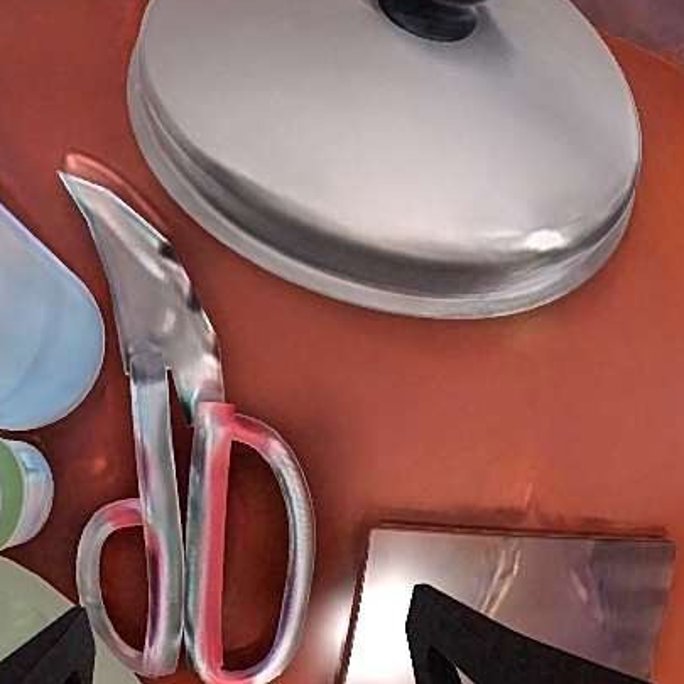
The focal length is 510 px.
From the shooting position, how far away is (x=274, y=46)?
17.3 centimetres

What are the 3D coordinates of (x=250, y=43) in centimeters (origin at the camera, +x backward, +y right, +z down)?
(-17.4, -2.8, -11.5)

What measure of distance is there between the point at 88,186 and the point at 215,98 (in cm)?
6.2

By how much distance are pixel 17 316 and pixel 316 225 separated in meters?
0.100

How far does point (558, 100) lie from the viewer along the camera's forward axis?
0.619 feet

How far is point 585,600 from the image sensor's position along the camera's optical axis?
0.177m

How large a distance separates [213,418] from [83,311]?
0.184 feet

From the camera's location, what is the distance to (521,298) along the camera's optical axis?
0.670 feet

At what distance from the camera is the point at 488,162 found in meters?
0.178

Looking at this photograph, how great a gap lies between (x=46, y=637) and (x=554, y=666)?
0.287 ft

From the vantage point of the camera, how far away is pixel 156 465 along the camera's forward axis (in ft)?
0.514

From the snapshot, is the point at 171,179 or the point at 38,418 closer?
the point at 38,418

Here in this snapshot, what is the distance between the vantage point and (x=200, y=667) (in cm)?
14.3

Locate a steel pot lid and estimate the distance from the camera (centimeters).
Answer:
(485, 162), 17.8 centimeters

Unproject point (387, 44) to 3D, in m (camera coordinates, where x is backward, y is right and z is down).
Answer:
(-0.174, 0.022, -0.112)

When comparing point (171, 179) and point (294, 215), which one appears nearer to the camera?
point (294, 215)

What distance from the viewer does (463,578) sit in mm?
171

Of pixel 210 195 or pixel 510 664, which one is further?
pixel 210 195
